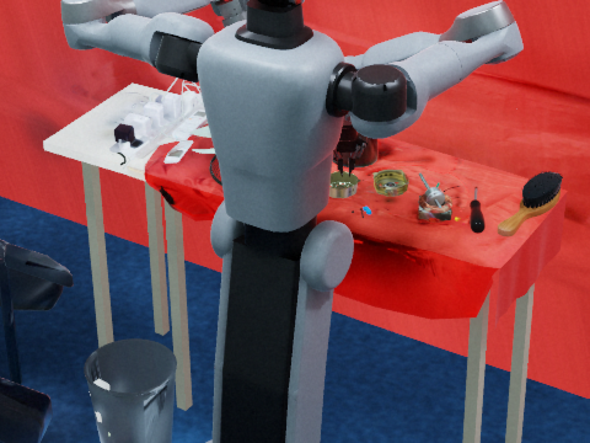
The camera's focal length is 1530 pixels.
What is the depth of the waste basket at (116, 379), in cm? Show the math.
Actual size ≈ 21.0 cm
Edges: (90, 390), (174, 390)
Size in the image = 174 - 90 = 84 px
Depth = focal length · actual size / size in the image = 1530 · 21.0 / 84 = 382.5 cm
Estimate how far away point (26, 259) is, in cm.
369.1
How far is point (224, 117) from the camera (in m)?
2.879
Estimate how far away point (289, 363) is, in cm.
311.5
